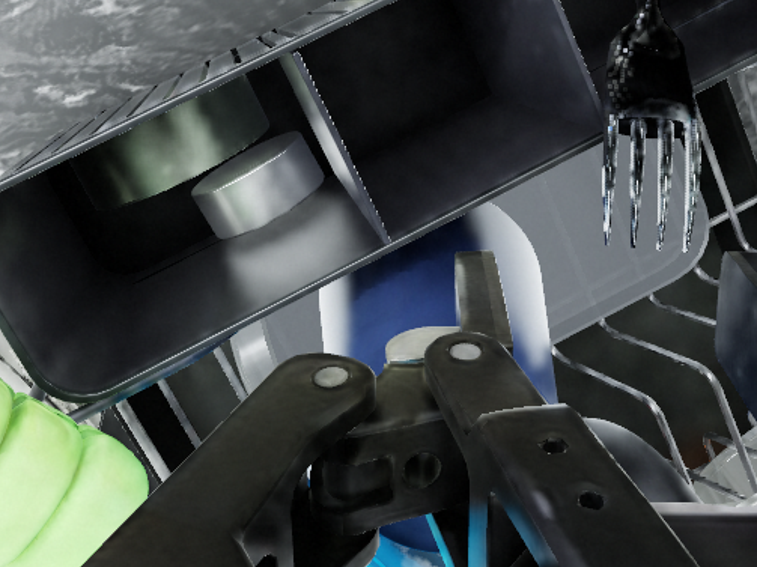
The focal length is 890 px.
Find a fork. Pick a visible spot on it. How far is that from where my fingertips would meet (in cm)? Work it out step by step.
Where the fingertips would meet: at (602, 297), depth ≈ 17.0 cm
Fork: at (640, 106), depth ≈ 23.0 cm
Ahead = object depth − fingertip depth = 23.0 − 17.0 = 6.0 cm
Right of the fingertips ≈ 2.3 cm
Down from the fingertips ≈ -4.0 cm
Straight-line distance = √(ahead² + right² + down²) = √(6.0² + 2.3² + (-4.0)²) = 7.6 cm
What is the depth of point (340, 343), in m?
0.25
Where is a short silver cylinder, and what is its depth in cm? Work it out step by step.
Location: (247, 197)
Edge pixels: (206, 217), (312, 153)
Apparent size = √((312 − 206)² + (217 − 153)²) = 124 px
Real size ≈ 4.1 cm
Distance = focal length × real size / apparent size = 890 × 4.1 / 124 = 29.4 cm
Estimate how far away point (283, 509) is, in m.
0.10
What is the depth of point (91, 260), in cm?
31.2
